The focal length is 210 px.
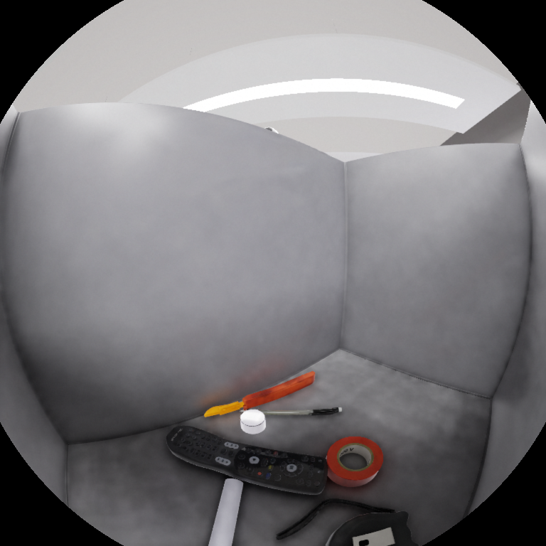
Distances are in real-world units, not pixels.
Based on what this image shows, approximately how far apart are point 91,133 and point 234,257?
9.48 inches

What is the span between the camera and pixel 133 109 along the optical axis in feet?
0.523

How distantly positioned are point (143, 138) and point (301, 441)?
0.412 metres

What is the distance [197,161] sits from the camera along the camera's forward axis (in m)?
0.223

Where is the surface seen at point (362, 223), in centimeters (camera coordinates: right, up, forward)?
(17.7, 9.8, 39.4)

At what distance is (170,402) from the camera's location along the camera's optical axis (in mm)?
230

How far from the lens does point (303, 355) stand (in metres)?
0.382

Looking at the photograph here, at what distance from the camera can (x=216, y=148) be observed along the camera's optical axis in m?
0.234

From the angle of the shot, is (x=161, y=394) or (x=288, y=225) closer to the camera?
(x=161, y=394)

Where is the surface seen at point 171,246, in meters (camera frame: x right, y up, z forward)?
(-0.113, 0.030, 0.219)

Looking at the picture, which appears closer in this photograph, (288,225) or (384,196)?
(288,225)

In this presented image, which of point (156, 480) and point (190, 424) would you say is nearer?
point (156, 480)

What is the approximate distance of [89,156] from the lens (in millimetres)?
143

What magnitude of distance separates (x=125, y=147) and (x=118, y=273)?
5.47 inches

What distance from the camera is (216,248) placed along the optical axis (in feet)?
0.833

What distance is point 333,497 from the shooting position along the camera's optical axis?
126mm

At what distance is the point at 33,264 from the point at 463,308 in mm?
571
